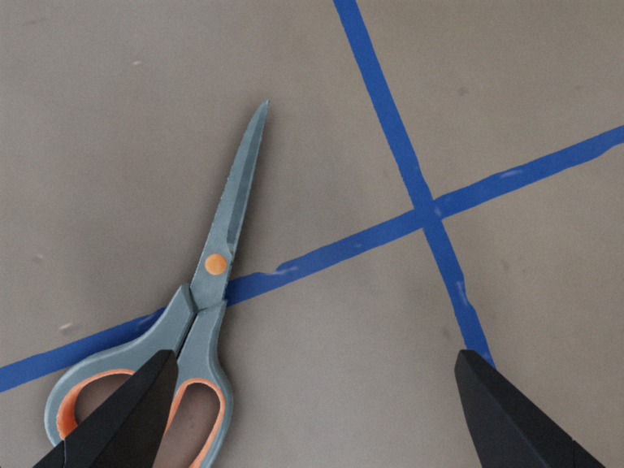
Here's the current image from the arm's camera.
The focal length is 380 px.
What lateral offset separates the spot at (x=509, y=35) from the gripper's fingertips? Answer: 3.8 in right
Please tell me the depth of the spot at (x=224, y=140) as seen from the camera. Answer: about 7.4 in
I need to point straight at the spot at (x=224, y=140). How much left/right, how much up/down? Answer: 1.7 in left, 1.5 in up
left or right for the spot at (x=351, y=224) Answer: right
Forward distance along the gripper's axis, fingertips to the spot at (x=509, y=35)? Answer: about 5.3 in
